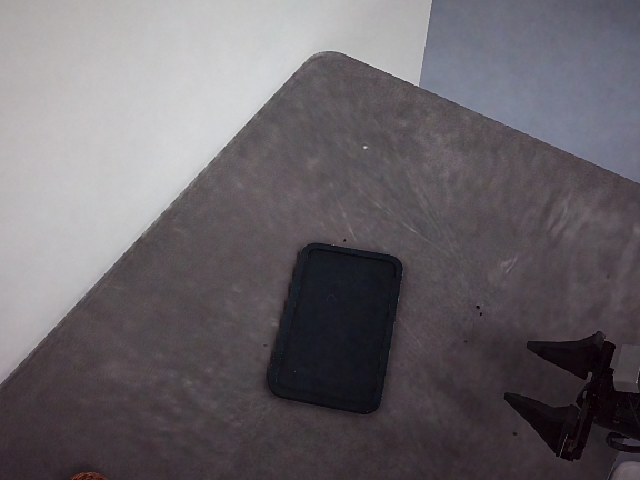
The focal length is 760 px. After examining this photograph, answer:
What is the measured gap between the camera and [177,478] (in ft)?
3.352

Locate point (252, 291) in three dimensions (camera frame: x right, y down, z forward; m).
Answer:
(-0.105, 0.081, 1.189)

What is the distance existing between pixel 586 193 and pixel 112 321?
2.640 ft

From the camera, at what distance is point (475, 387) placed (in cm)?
110.2

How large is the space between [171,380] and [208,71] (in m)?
0.483

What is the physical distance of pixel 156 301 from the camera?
117.7 cm

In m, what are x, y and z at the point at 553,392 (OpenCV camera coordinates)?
(0.332, 0.217, 1.099)

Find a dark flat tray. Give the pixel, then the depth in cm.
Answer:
(319, 362), 111.6 cm

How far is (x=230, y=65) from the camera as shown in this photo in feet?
4.116

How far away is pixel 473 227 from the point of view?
4.145 ft

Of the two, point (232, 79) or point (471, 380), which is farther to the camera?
point (232, 79)

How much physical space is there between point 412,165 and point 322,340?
14.95 inches

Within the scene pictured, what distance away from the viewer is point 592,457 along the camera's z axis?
1.046m

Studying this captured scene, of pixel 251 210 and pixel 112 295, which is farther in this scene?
pixel 251 210

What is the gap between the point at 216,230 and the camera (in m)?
1.255

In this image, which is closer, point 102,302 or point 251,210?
point 102,302

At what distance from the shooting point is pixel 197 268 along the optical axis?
1213 mm

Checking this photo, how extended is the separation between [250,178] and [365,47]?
0.569m
